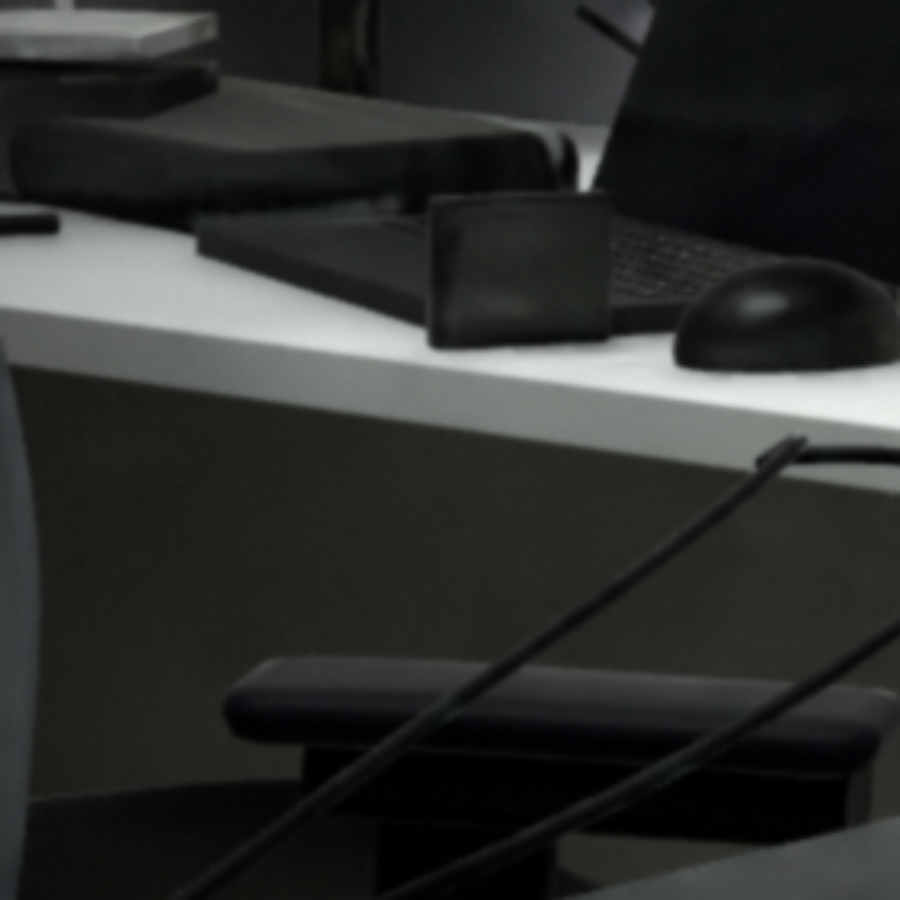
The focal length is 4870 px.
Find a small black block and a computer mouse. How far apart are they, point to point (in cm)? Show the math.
Small black block: at (478, 293), depth ≈ 199.8 cm
Computer mouse: at (731, 312), depth ≈ 195.9 cm
Offset across the image ≈ 10.5 cm
Depth offset = 199.8 - 195.9 = 3.9 cm
Straight-line distance = √(offset across the image² + depth offset²) = √(10.5² + 3.9²) = 11.2 cm
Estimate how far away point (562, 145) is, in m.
2.408
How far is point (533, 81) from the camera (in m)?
2.879
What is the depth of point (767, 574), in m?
2.892
